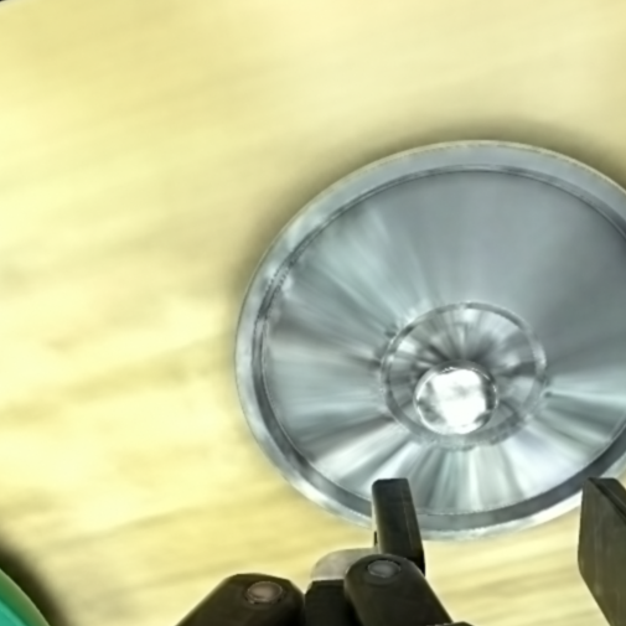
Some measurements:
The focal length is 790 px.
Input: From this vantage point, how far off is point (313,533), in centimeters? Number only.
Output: 24.3
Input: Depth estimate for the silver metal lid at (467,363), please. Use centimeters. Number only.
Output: 19.7
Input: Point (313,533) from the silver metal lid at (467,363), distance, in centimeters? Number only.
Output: 8.2
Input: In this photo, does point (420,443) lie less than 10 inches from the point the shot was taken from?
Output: Yes
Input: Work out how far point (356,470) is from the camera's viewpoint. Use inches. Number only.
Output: 8.8
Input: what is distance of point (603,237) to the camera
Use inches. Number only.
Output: 7.6
